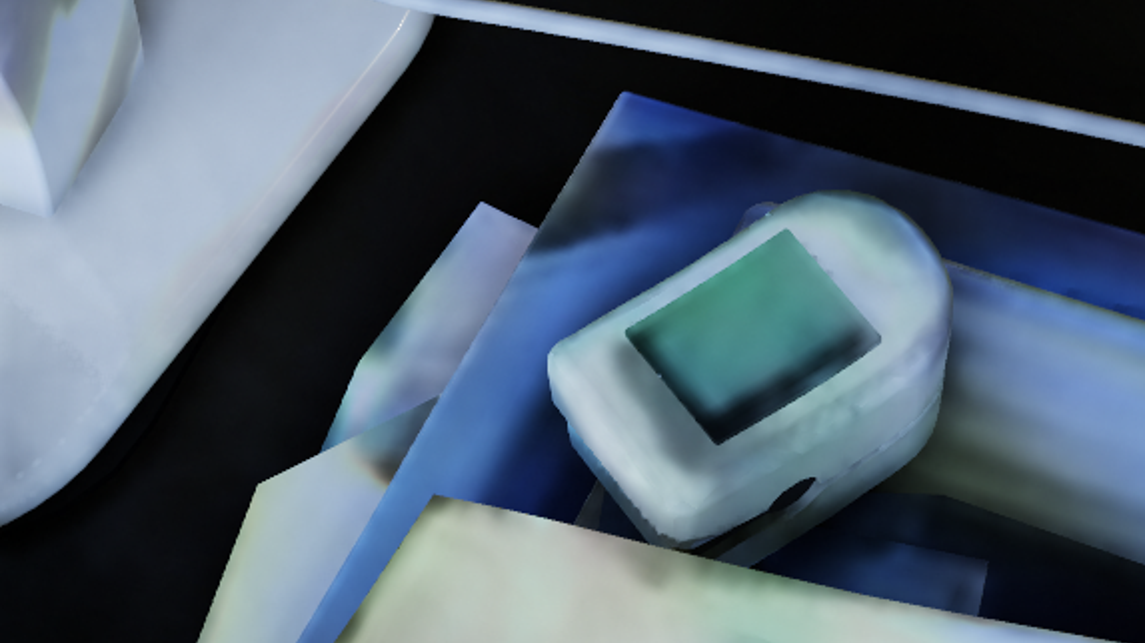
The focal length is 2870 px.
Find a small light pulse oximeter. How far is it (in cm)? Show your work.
Pixel: (766, 356)
Edges: (603, 486), (946, 273)
Size in pixels = √((946 − 603)² + (486 − 273)²) = 404 px
Physical size ≈ 6.1 cm
Depth = focal length × physical size ÷ size in pixels = 2870 × 6.1 ÷ 404 = 43.3 cm
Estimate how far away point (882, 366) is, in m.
0.415
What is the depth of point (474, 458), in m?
0.454
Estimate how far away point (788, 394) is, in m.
0.413
